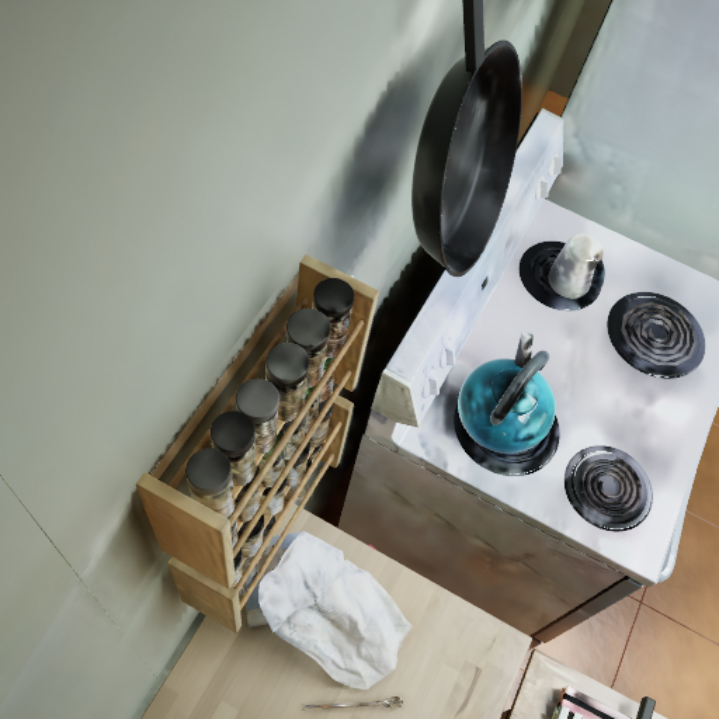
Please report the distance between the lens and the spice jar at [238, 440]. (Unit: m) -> 0.78
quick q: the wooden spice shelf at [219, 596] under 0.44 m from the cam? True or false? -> False
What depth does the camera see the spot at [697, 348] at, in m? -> 1.78
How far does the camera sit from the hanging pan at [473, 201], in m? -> 1.07
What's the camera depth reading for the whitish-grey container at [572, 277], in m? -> 1.74
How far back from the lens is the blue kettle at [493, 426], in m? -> 1.53
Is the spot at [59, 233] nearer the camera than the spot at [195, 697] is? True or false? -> True
